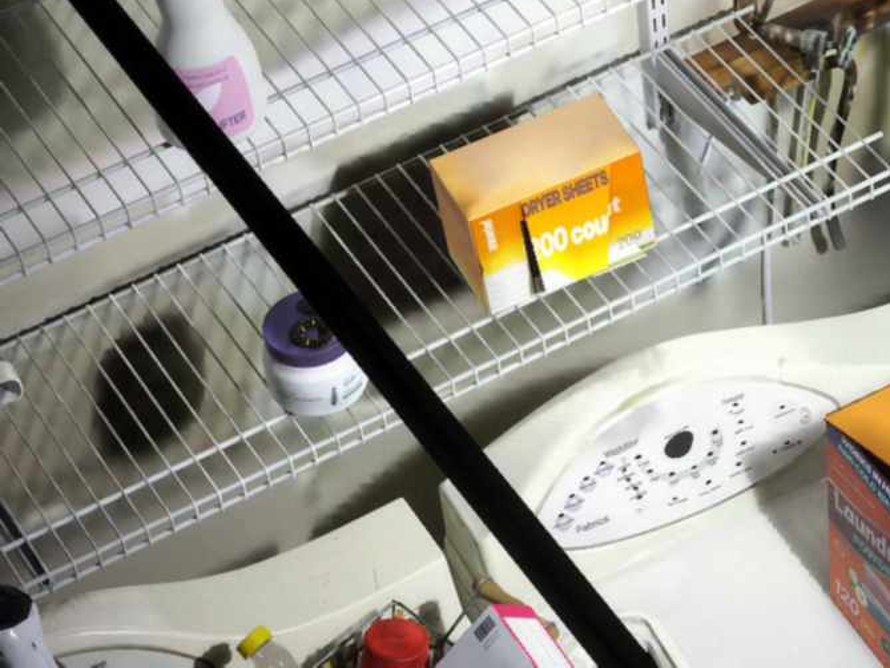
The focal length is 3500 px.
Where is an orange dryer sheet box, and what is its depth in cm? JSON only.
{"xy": [588, 181], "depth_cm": 335.4}
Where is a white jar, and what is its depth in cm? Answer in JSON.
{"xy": [339, 383], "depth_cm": 331.1}
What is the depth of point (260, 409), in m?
3.746
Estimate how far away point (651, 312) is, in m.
3.992
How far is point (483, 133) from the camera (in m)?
3.671
